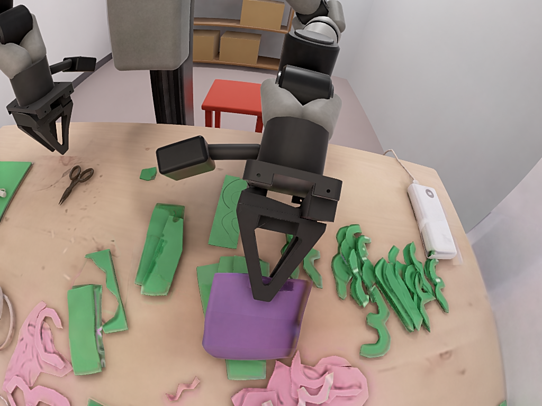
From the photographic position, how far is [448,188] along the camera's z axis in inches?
42.66

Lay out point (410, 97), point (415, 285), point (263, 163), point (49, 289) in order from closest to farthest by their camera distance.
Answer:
1. point (263, 163)
2. point (49, 289)
3. point (415, 285)
4. point (410, 97)

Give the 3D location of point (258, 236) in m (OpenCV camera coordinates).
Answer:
(-0.016, 0.044, 0.317)

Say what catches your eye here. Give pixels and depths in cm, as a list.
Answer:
- green sheet (166, 240): 28.0 cm
- small pink offcut (195, 382): 19.3 cm
- purple sheet (233, 308): 19.1 cm

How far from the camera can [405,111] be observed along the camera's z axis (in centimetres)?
151.5

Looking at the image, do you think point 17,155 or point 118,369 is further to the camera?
point 17,155

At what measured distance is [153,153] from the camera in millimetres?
379

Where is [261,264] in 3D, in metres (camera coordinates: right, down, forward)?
(-0.011, 0.072, 0.283)

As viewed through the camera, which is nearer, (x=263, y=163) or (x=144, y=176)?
(x=263, y=163)

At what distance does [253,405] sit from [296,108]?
281 millimetres

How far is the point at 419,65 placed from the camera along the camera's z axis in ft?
4.29

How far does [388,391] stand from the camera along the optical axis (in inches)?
8.16

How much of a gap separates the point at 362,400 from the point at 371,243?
21.9cm

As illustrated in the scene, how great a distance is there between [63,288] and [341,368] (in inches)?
13.70

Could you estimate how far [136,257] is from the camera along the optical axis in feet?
0.88

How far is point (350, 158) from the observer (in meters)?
0.45

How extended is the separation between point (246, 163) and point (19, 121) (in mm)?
329

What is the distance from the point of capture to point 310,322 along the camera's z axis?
0.842ft
